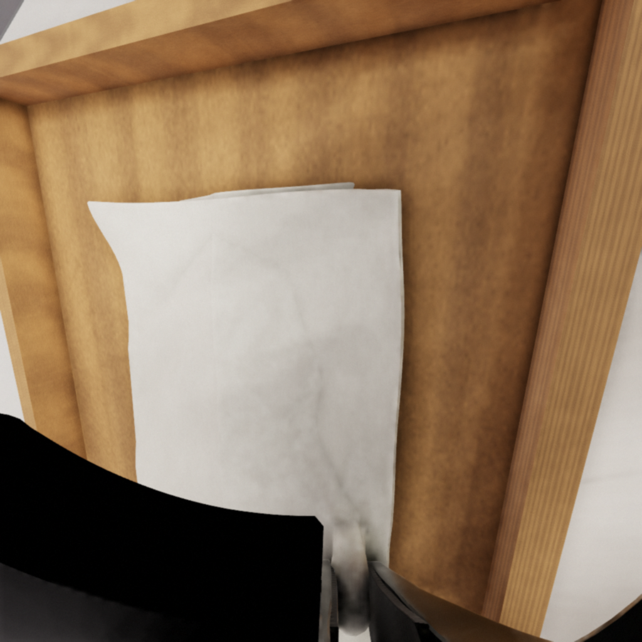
Of the spot at pixel 166,220 and the spot at pixel 213,18, the one farther from the camera is the spot at pixel 166,220.
Relative to the camera, the spot at pixel 116,389 is deeper than the spot at pixel 594,192 by 9 cm.
Ranking the spot at pixel 208,402 and the spot at pixel 365,70 by depth, the farther comes out as the spot at pixel 208,402.
As the crow flies, the spot at pixel 213,18 to the spot at pixel 310,46 is 2 cm.
